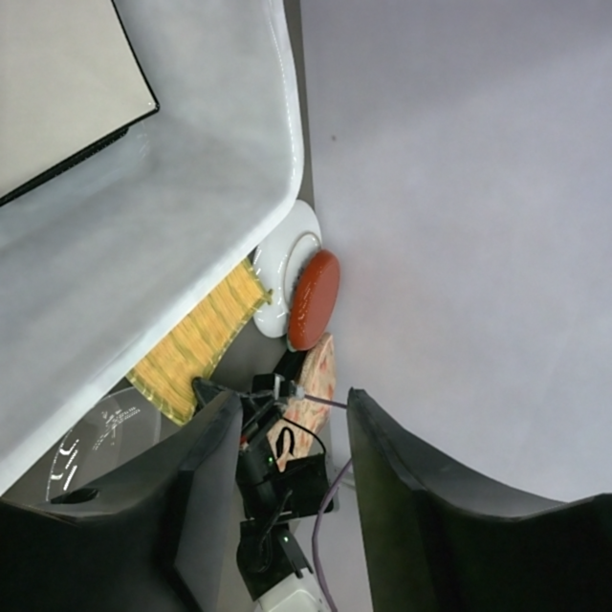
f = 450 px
Prompt: Out of the spot at pixel 554,76 and the red plate at 306,311, which is closer in?
Response: The spot at pixel 554,76, I think.

Prompt: whether the spot at pixel 383,149 is farther from the viewer than the spot at pixel 539,76
True or false?
Response: True

Prompt: At what distance from the camera does the spot at pixel 213,507 appear?
Response: 102mm, roughly.

Prompt: Which of the spot at pixel 450,50 and the spot at pixel 588,369 is at the front, depth-wise?
Response: The spot at pixel 450,50 is closer to the camera.

Prompt: depth of the spot at pixel 171,84
Response: Maybe 351mm.

Prompt: If you stretched a string from the spot at pixel 588,369 straight to the red plate at 306,311, how long would it be?
Response: roughly 438mm

